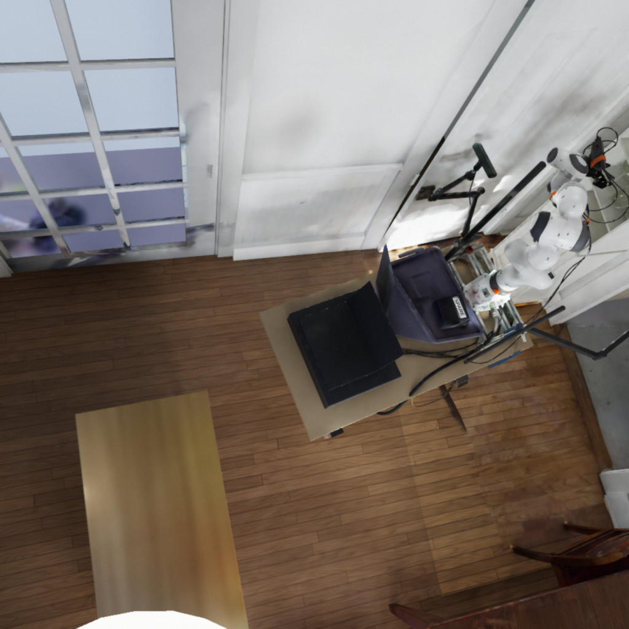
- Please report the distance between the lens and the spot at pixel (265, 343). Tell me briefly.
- About 344cm from the camera.
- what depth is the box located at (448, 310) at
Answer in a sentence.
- Its depth is about 261cm.
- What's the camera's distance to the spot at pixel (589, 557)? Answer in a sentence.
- It's about 272cm away.
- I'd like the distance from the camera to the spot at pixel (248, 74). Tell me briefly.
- Depth: 209cm.
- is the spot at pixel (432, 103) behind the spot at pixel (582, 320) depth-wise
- no
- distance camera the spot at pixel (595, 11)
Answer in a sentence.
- The camera is 207cm from the spot at pixel (595, 11).
